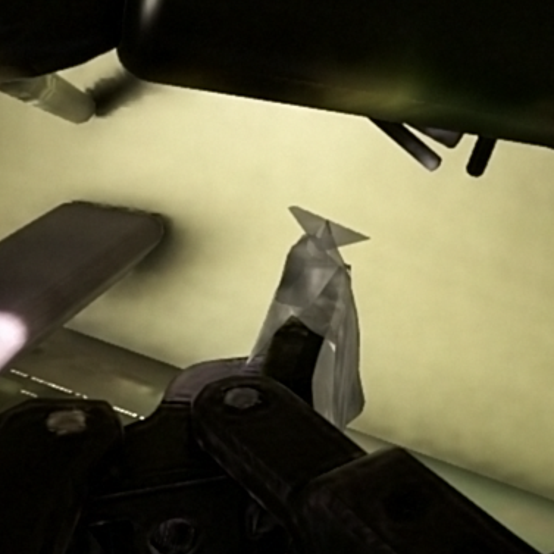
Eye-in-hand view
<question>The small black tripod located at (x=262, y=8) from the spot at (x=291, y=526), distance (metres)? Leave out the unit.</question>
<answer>0.050</answer>
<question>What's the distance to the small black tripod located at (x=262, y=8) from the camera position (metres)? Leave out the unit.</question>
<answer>0.078</answer>
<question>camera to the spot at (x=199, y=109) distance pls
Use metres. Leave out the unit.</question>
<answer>0.306</answer>
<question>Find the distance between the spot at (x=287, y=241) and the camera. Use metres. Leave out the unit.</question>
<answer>0.312</answer>
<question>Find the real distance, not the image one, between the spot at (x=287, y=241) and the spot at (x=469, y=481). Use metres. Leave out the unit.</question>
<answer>0.096</answer>
